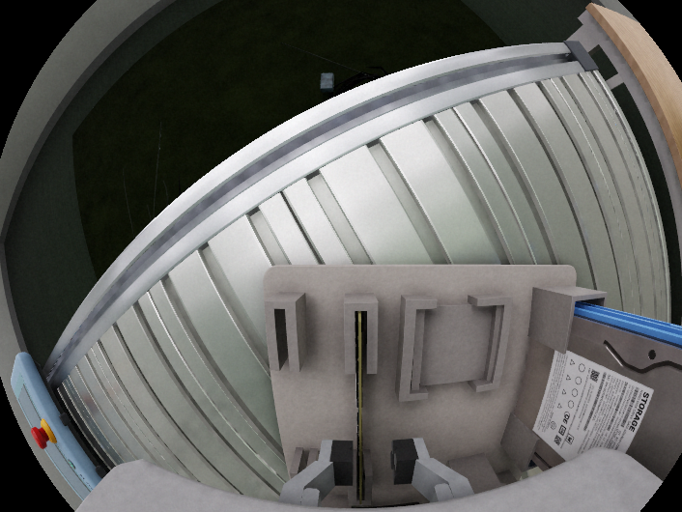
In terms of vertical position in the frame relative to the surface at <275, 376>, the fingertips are further down.
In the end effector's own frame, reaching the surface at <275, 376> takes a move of 5.6cm left, 2.2cm up and 3.5cm forward.
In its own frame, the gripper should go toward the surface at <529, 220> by 10.6cm right and 11.7cm up.
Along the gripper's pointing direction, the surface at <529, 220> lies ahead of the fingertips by 4.3cm.
